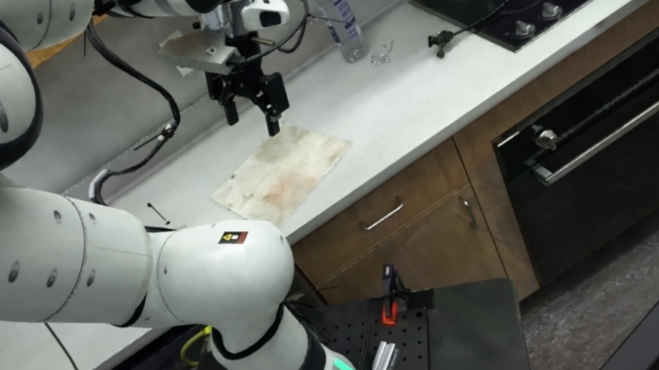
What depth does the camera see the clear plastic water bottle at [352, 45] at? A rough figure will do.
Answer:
1.5 metres
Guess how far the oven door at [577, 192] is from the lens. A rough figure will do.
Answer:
1.4 metres
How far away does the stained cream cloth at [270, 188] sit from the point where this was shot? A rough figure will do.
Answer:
1.3 metres
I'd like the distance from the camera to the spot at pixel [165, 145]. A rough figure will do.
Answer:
1.6 metres
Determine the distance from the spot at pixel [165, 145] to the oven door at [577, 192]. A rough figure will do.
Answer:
1.2 metres
